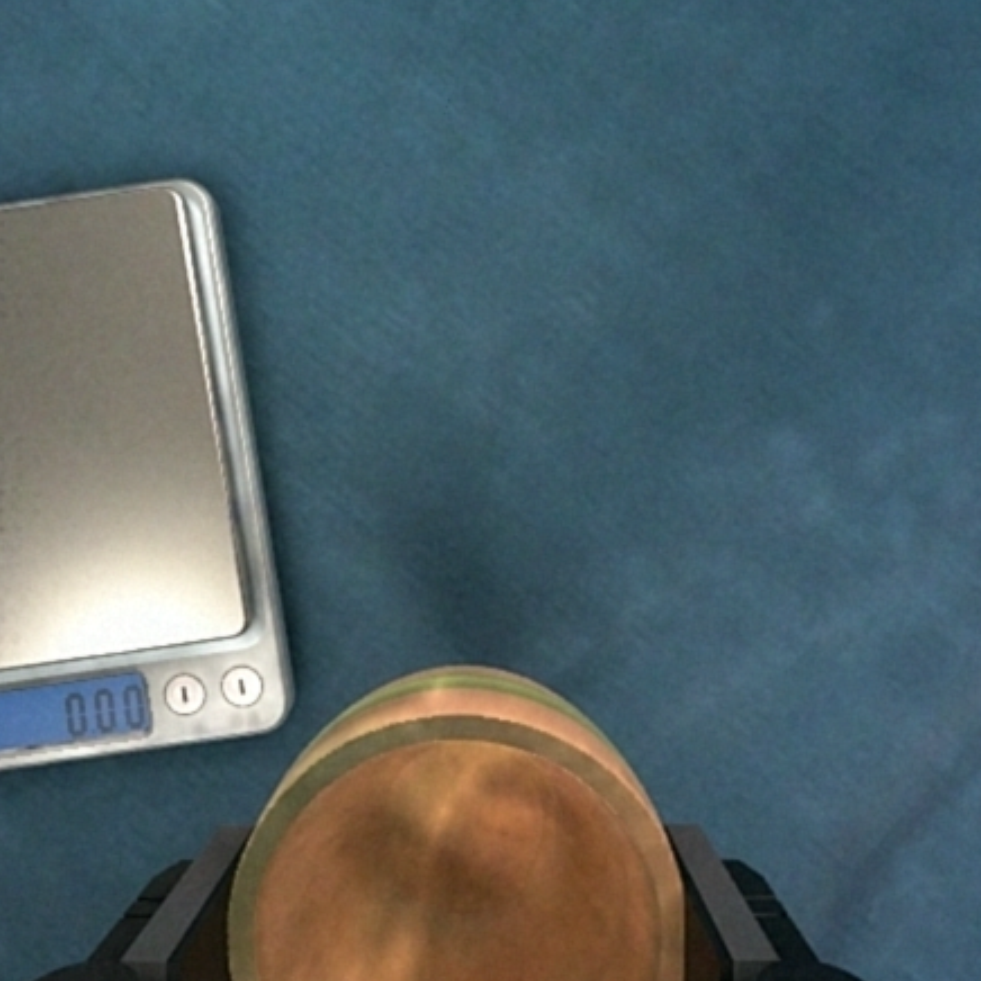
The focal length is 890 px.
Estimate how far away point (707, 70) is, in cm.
20.1
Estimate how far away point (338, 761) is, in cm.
11.1
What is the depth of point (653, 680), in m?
0.208
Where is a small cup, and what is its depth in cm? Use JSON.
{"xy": [397, 914], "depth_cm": 14.4}
